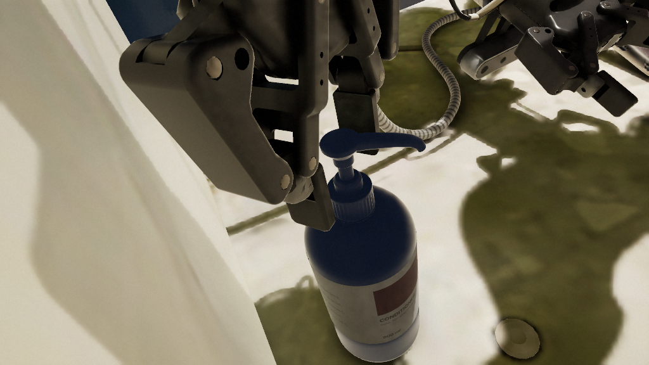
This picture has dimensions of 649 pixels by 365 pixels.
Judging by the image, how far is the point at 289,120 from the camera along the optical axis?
0.147 meters

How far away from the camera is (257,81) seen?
14.4 centimetres

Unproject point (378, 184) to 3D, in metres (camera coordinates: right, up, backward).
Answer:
(0.063, -0.002, -0.442)

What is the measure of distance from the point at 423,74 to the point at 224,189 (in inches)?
20.89

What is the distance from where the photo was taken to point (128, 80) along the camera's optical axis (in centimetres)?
9.7

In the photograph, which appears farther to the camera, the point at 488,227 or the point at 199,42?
the point at 488,227

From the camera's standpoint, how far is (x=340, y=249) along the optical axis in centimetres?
21.3

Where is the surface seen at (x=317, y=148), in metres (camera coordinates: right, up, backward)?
(-0.003, 0.013, -0.144)

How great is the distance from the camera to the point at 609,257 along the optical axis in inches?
12.82

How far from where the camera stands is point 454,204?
399 mm

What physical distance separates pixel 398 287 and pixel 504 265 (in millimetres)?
160

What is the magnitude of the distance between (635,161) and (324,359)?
375mm

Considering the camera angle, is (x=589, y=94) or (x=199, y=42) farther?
(x=589, y=94)

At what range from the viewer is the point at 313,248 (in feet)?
0.736

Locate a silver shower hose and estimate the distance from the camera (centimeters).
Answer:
[388, 125], 41.8 centimeters

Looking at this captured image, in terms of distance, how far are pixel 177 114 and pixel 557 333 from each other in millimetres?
319

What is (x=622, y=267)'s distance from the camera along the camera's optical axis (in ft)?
1.042

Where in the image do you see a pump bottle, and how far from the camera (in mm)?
(371,279), 215 mm
